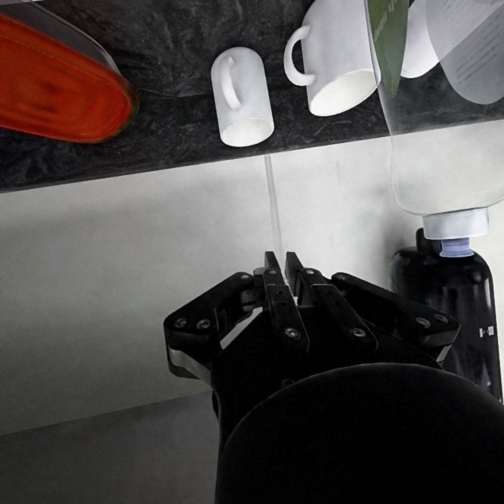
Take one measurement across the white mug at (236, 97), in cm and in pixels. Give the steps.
Real span ≈ 7.3 cm
Edge pixels: (214, 101), (268, 92)
Apparent span = √((268 − 214)² + (101 − 92)²) = 55 px
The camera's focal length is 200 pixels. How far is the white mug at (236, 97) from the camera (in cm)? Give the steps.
Depth = focal length × real span / apparent span = 200 × 7.3 / 55 = 26.5 cm
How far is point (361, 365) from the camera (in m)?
0.04
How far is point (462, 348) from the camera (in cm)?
27.4
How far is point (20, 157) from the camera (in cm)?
30.9
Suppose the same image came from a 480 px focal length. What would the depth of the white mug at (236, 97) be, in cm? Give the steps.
Depth = focal length × real span / apparent span = 480 × 7.3 / 55 = 63.7 cm
